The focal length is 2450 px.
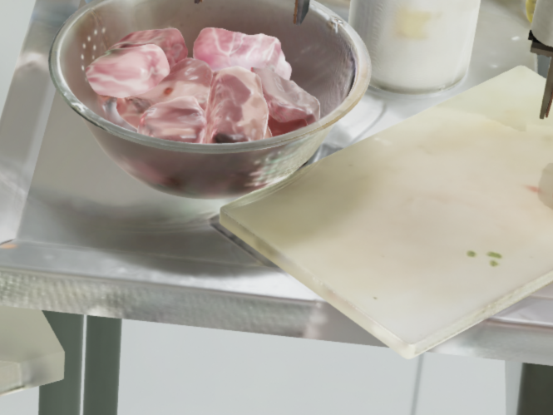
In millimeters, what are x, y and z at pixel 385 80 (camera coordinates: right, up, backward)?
(96, 113, -2171)

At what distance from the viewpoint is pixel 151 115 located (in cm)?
202.0

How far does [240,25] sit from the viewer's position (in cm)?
214.5

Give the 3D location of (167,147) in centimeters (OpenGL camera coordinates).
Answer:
(-8.6, 4.7, -193.0)

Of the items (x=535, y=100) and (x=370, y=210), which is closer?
(x=370, y=210)

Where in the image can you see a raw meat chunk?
[214,45]

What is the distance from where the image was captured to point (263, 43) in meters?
2.077

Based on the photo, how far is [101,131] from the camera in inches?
77.86

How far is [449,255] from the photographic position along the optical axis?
1.965 meters

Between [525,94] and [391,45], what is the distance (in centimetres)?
12.9

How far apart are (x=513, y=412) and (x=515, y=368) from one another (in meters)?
0.040

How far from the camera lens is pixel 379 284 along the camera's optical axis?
75.89 inches

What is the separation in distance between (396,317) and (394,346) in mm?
25

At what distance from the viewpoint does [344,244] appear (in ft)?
6.451

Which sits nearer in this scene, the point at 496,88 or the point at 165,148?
the point at 165,148

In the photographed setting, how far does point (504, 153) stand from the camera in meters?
2.090

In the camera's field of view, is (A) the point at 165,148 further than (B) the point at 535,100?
No

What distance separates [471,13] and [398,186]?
0.205 m
